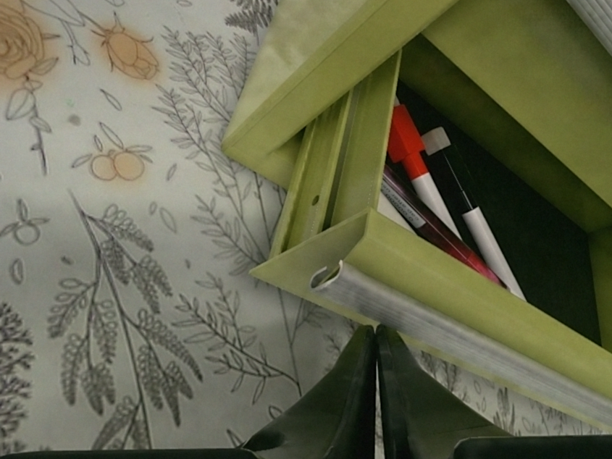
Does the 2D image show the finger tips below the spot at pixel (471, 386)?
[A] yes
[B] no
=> B
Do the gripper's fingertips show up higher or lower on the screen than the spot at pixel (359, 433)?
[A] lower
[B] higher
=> B
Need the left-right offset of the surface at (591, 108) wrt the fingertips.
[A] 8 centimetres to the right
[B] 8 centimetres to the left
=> A
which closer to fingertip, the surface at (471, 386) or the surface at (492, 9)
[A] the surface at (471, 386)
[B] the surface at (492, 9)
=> B
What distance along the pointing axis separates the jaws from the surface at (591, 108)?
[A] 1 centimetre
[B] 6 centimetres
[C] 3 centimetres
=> B
